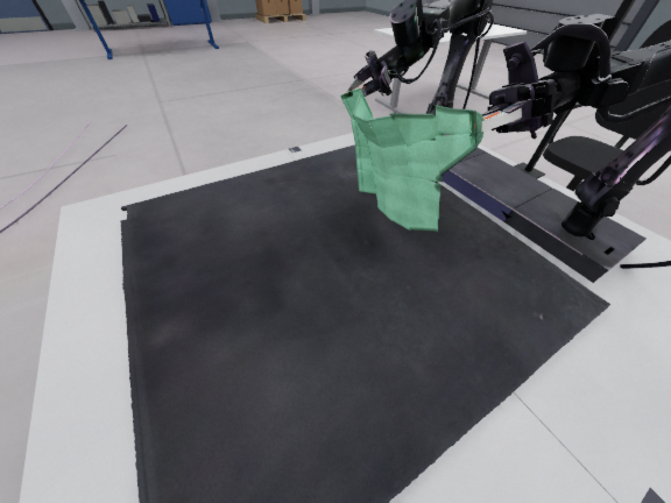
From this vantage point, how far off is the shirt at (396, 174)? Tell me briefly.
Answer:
Maybe 0.619 meters.
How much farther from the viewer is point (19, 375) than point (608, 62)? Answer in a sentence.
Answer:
My estimate is 0.853 meters.
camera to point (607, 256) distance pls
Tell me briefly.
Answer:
Roughly 0.665 meters.
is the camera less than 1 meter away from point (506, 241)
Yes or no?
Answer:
yes
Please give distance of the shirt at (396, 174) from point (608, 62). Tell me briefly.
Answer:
Close to 0.366 meters.
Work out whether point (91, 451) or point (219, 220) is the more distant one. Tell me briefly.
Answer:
Point (219, 220), I'd say.
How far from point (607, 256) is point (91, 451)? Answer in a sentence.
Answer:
They're about 1.165 meters apart.
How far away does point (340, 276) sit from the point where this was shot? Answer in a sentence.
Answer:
I'd estimate 0.679 meters.
